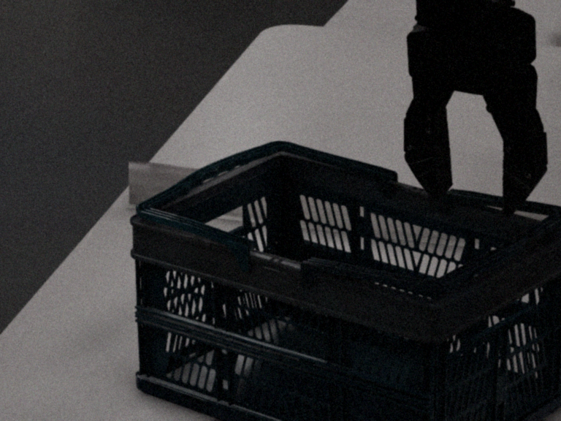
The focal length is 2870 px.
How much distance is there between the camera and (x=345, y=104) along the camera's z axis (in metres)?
3.02

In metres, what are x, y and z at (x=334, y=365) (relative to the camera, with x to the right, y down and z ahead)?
(0.042, 0.120, 2.224)

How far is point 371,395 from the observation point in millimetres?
2205

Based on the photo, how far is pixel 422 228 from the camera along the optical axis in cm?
237.2

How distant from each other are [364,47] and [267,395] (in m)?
0.91

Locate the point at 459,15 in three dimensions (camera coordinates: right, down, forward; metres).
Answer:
(0.129, -0.141, 2.076)

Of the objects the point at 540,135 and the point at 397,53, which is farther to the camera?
the point at 397,53

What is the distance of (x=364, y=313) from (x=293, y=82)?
92.5 centimetres

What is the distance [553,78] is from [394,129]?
236 millimetres

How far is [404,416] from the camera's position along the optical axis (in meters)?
2.31

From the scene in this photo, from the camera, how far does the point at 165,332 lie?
2332mm

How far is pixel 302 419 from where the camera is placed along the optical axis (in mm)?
2309

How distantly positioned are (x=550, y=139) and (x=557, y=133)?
0.02m

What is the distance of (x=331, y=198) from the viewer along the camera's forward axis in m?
2.42

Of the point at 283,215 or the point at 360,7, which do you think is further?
the point at 360,7

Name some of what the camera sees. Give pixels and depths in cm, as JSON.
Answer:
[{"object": "dark crate", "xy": [324, 327], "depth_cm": 247.1}]

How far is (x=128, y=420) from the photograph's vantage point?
231.8cm
